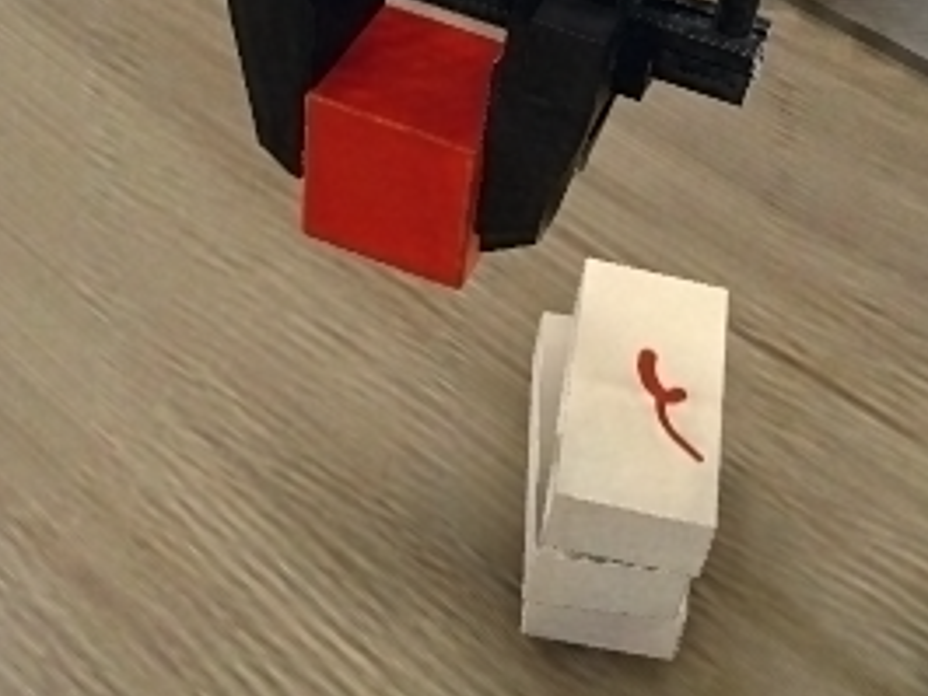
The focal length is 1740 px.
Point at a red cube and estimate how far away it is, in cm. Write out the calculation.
Pixel: (369, 169)
Edges: (385, 263), (410, 10)
Span in the image = √((410 - 385)² + (263 - 10)²) = 254 px
Actual span ≈ 4.2 cm
Distance from the camera = focal length · actual span / span in the image = 1740 · 4.2 / 254 = 28.8 cm
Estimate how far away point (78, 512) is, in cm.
34.5
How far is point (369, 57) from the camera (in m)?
0.280
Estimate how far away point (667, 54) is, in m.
0.255
